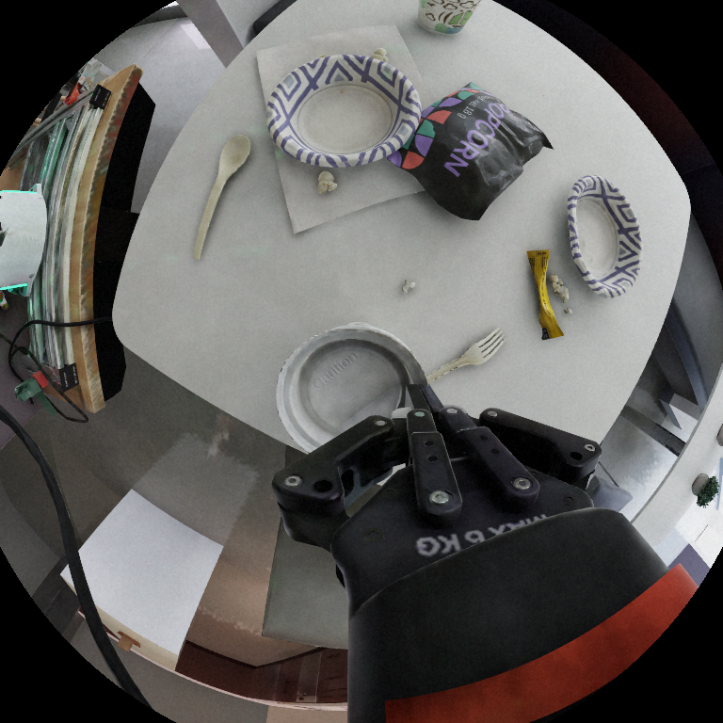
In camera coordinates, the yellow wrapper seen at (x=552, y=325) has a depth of 10.6 inches.
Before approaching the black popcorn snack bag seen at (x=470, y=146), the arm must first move 2.5 inches to the right and 7.8 inches up.
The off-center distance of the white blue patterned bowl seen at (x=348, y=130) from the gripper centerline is 1.8 inches to the left.
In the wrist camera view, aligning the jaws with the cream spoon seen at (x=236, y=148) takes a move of 6.6 inches to the left and 9.0 inches up.
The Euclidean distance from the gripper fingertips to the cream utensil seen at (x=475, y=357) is 5.7 inches.
